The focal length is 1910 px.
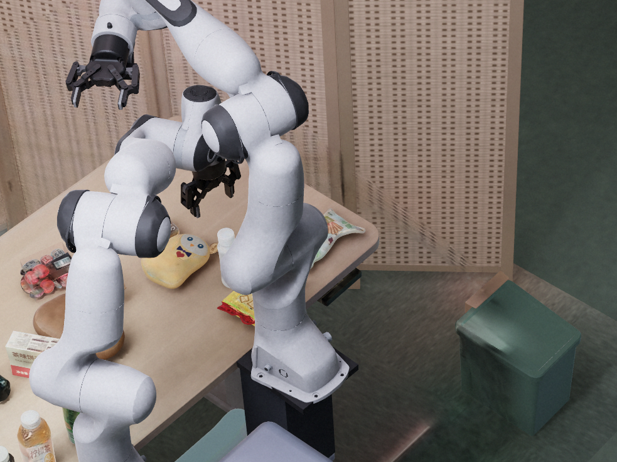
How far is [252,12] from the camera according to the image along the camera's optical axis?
15.355 feet

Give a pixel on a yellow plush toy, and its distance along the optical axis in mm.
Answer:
[162,267], 4283 mm

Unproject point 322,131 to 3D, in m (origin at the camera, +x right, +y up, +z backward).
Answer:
(0.037, 0.258, -4.919)

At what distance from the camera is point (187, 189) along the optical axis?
4074 mm

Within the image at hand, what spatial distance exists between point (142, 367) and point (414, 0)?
3.756ft

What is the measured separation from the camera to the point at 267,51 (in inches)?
187.43

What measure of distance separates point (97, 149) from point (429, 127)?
92.1 cm

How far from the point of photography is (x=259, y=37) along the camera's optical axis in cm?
473.3

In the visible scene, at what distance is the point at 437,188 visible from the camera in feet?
16.52

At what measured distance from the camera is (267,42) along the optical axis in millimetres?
4740

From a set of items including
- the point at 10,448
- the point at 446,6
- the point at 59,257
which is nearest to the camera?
the point at 10,448

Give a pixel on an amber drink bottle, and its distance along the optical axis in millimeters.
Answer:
(39, 439), 3864 millimeters

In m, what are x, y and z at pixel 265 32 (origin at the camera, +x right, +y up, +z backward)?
(-0.106, 0.492, -4.718)

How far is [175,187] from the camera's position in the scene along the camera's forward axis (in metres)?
4.55

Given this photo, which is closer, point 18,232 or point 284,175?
point 284,175

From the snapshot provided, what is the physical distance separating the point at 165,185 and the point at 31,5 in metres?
1.34

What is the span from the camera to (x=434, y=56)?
471.7 centimetres

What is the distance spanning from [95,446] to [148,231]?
47.2cm

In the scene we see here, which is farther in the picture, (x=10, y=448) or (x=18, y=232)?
(x=18, y=232)
